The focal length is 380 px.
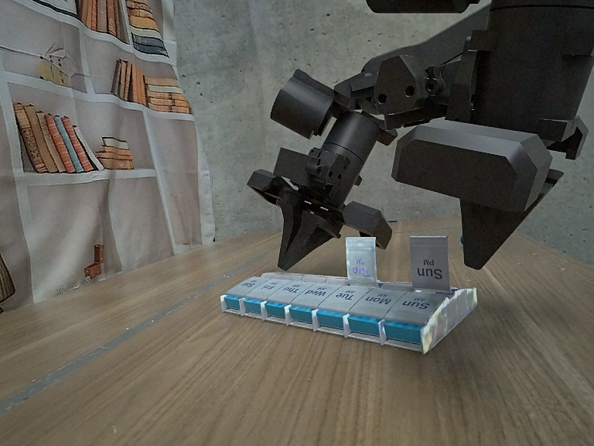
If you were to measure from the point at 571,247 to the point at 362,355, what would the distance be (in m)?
0.94

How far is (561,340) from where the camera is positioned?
258 millimetres

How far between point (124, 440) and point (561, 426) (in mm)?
216

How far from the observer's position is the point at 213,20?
1.15 meters

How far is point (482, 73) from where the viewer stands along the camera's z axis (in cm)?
21.5

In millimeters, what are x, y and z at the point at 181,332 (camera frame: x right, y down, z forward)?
(-110, 104, 365)

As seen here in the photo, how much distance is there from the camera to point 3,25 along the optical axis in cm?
59.0

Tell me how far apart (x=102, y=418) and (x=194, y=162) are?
0.87 meters

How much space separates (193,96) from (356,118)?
887mm

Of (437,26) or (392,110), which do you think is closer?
(392,110)

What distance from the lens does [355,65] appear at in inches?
41.37

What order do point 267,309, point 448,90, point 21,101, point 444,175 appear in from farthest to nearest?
point 21,101, point 267,309, point 448,90, point 444,175

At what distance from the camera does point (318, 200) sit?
45.7 cm

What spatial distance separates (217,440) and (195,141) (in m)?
0.93

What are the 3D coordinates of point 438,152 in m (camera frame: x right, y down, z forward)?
(0.063, -0.031, 0.170)

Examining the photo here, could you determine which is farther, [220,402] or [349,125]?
[349,125]

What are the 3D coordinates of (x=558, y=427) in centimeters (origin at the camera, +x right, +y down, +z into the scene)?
(11.9, 9.3, 17.5)

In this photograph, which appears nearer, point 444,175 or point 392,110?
point 444,175

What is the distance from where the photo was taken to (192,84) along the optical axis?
119.3 centimetres

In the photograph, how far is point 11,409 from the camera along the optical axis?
25.3 cm

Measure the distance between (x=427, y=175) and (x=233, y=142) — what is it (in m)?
1.06

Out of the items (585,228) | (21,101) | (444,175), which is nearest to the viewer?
(444,175)

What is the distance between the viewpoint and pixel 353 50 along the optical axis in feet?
3.44
